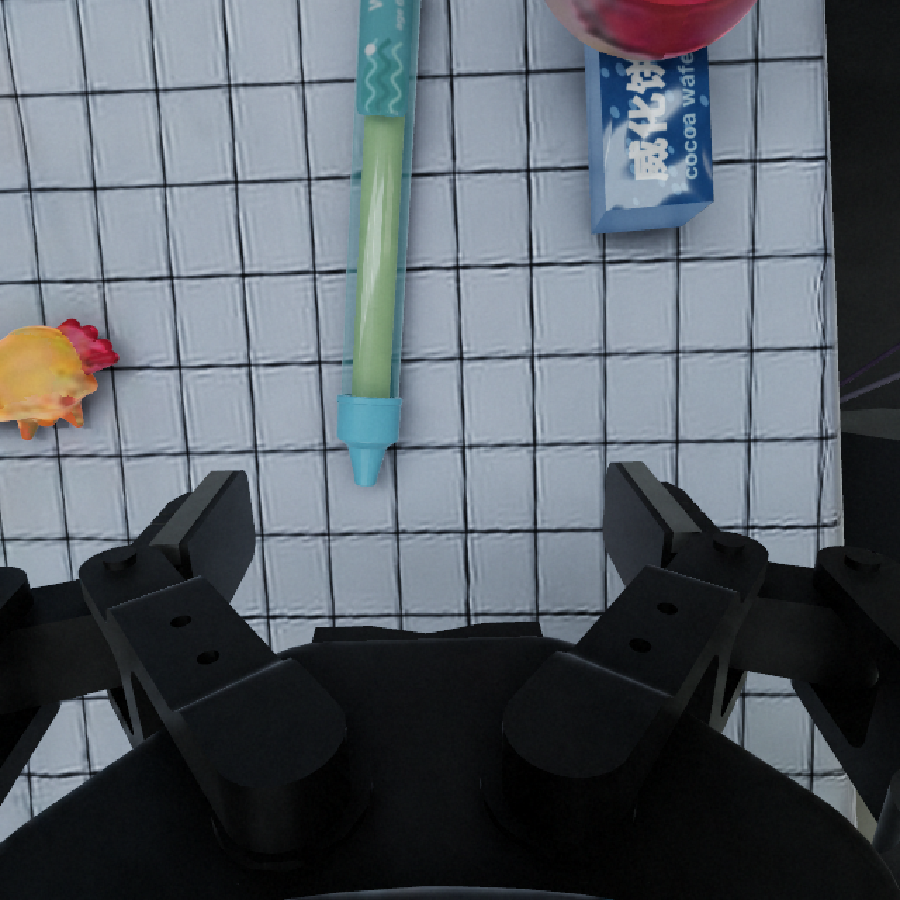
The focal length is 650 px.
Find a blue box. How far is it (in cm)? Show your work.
Pixel: (651, 149)
Endpoints: (646, 60), (653, 229)
Apparent size = sqrt((653 - 646)^2 + (229 - 60)^2) = 169 px
Real size: about 7.7 cm
Distance from the camera = focal length * real size / apparent size = 650 * 7.7 / 169 = 29.6 cm
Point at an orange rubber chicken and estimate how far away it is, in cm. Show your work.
Pixel: (30, 364)
Endpoints: (48, 326), (65, 420)
Apparent size = sqrt((65 - 48)^2 + (420 - 326)^2) = 96 px
Real size: about 5.2 cm
Distance from the camera = focal length * real size / apparent size = 650 * 5.2 / 96 = 35.2 cm
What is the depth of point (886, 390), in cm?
89.4
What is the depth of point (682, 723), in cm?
7.1
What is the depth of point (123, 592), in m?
0.09
